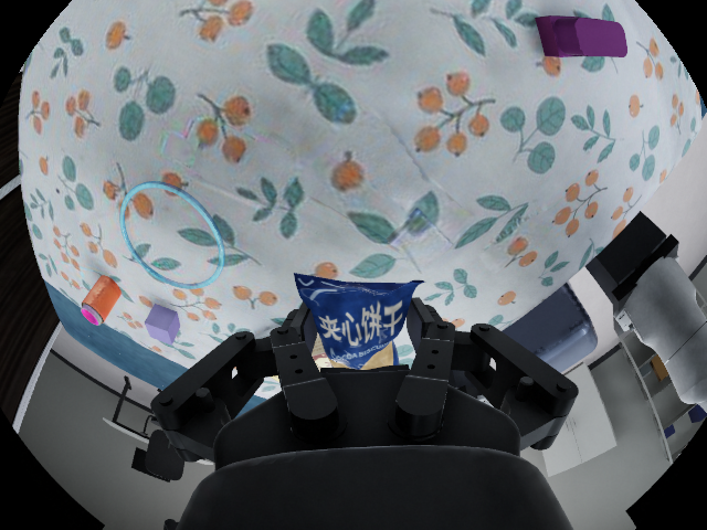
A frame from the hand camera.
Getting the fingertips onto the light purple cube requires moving 0.245m left, 0.075m down and 0.106m forward.
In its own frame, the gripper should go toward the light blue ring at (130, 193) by 0.213m left and 0.088m up.
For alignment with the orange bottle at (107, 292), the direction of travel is left.
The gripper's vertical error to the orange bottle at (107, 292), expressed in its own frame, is 0.027m down.
